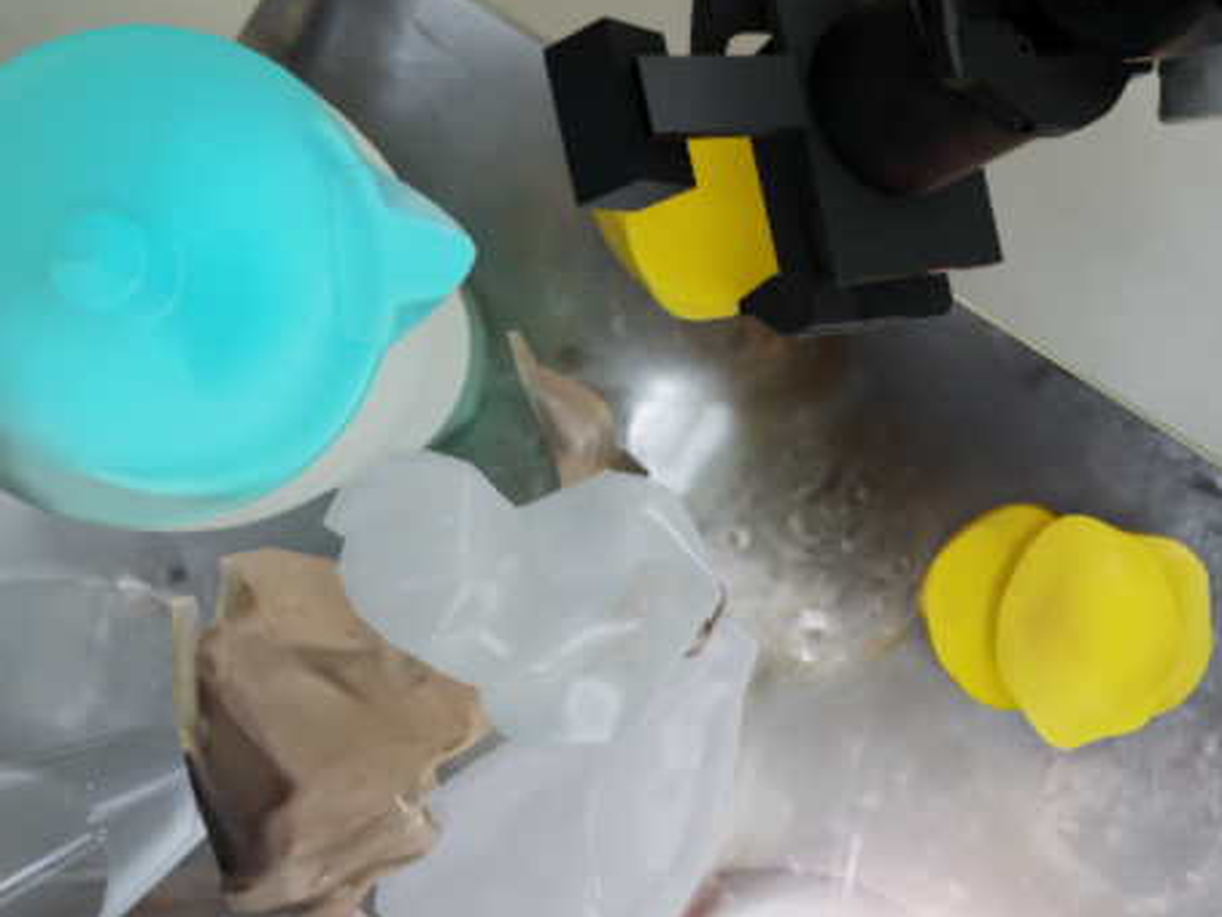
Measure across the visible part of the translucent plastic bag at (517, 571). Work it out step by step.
Physical span ≈ 9.2 cm
Opposite edges: (437, 671), (599, 472)
Apparent span = √((599 − 437)² + (671 − 472)²) = 257 px
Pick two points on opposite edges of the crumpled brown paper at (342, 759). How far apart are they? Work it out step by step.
Physical span ≈ 13.7 cm
Opposite edges: (294, 553), (372, 886)
Apparent span = √((372 − 294)² + (886 − 553)²) = 342 px
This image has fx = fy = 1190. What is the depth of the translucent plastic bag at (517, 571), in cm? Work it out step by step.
Depth = focal length × physical span ÷ apparent span = 1190 × 9.2 ÷ 257 = 42.6 cm
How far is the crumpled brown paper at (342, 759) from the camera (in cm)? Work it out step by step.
Depth = focal length × physical span ÷ apparent span = 1190 × 13.7 ÷ 342 = 47.7 cm
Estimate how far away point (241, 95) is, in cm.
32.7
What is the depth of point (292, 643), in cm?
46.0
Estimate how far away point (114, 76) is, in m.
0.326
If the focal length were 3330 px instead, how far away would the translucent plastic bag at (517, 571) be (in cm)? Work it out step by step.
Depth = focal length × physical span ÷ apparent span = 3330 × 9.2 ÷ 257 = 119.2 cm
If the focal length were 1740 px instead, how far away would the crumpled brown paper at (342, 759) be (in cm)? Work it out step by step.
Depth = focal length × physical span ÷ apparent span = 1740 × 13.7 ÷ 342 = 69.7 cm
